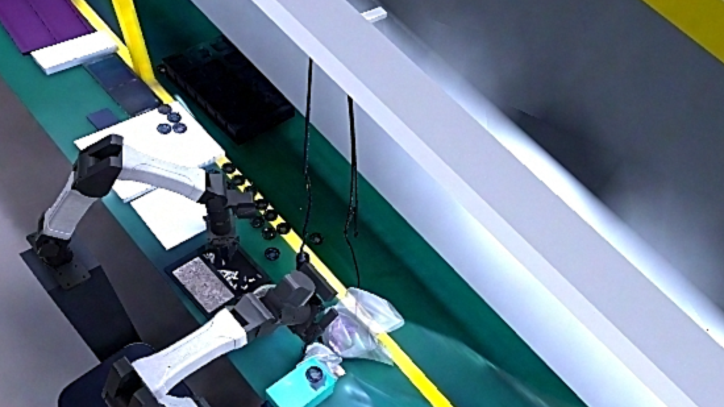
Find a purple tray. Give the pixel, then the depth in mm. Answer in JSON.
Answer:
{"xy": [41, 11], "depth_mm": 2082}

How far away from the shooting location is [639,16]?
1.969ft

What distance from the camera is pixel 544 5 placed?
2.264ft

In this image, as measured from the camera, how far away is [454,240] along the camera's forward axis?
1.037 meters

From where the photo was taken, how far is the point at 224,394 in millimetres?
2048

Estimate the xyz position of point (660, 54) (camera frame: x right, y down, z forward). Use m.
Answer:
(0.332, -0.156, 0.595)

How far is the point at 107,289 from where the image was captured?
1598 mm

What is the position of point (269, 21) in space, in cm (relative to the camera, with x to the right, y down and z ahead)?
(-17.4, -35.3, 122.6)

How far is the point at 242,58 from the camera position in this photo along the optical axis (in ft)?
6.578

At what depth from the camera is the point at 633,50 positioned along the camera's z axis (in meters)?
0.618

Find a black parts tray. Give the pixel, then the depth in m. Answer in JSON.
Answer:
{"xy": [244, 264], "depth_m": 1.563}

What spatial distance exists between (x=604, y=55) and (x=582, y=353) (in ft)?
1.648

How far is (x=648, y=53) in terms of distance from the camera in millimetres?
605
